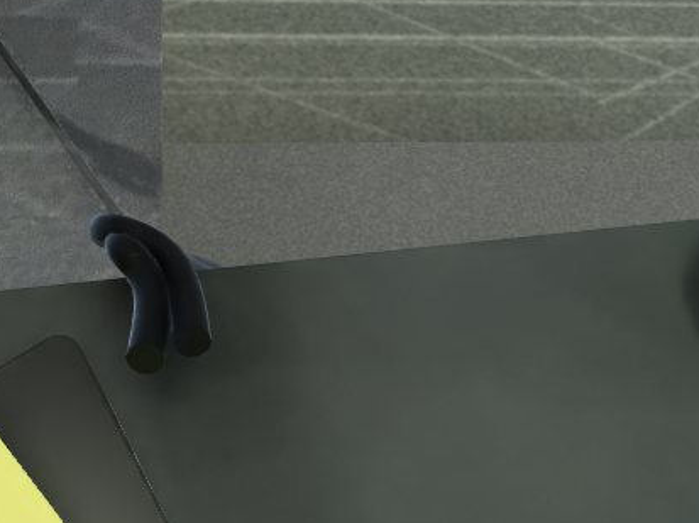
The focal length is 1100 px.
* **the spot at (374,295) or the spot at (413,82) nearer camera:** spot at (374,295)
* **the spot at (212,34) distance from lens (mm):** 1406
* **spatial distance the spot at (212,34) to the spot at (606,337) (mm):** 1178
* **the spot at (275,325)–the spot at (513,63) distance (mm):** 1206
* **lens-to-spot at (275,325) distance (mm):** 287
